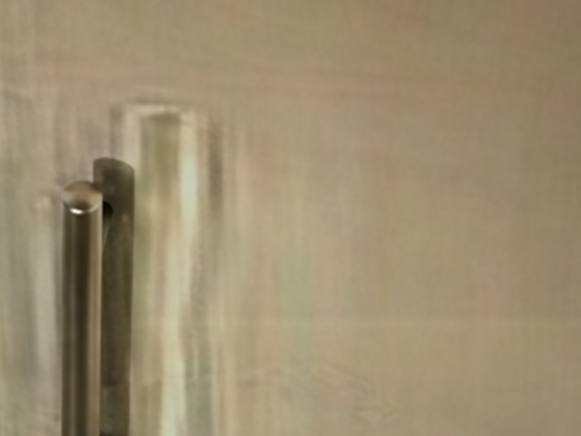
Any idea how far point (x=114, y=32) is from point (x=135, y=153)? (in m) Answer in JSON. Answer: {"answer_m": 0.055}
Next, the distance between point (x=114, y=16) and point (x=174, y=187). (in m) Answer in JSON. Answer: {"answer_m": 0.078}
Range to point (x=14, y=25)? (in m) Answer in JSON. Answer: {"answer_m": 1.140}
